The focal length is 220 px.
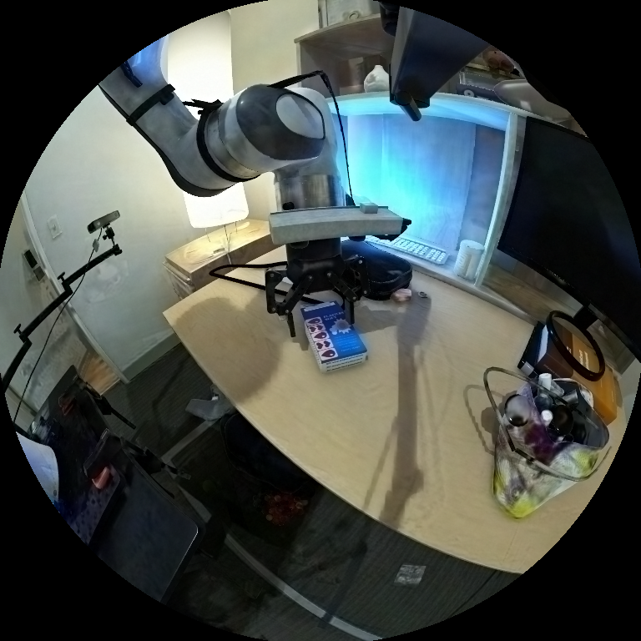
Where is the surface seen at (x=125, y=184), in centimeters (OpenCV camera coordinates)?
(-103.4, -72.4, 70.2)

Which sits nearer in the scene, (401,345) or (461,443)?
(461,443)

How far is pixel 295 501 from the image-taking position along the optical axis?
2.263 ft

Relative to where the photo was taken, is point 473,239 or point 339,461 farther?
point 473,239

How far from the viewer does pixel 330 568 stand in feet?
1.56

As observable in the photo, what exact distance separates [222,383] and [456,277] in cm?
60.1

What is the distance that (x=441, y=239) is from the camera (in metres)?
0.67

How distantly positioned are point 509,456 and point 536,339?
0.32m

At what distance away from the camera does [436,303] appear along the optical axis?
0.47 metres

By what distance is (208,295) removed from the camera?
52.3cm

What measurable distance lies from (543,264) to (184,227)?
1611 mm

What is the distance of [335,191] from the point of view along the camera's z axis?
0.762ft

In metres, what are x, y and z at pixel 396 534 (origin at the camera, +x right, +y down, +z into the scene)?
(0.309, 0.867, 0.570)

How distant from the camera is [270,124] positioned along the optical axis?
5.00 inches

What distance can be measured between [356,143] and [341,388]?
0.90 m

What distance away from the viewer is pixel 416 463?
0.745ft

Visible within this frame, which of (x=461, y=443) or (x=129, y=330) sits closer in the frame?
(x=461, y=443)
